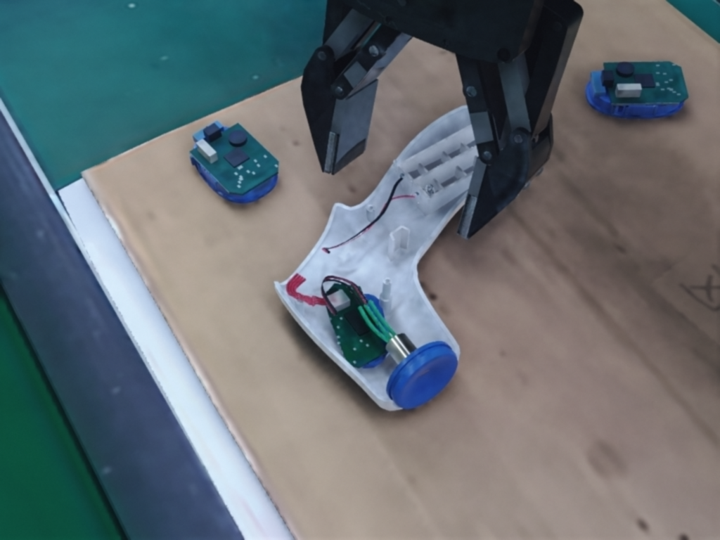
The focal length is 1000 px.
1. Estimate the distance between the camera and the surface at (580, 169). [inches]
18.4 inches
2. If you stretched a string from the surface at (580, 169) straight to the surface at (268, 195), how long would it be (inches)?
5.8 inches
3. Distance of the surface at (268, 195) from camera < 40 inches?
yes
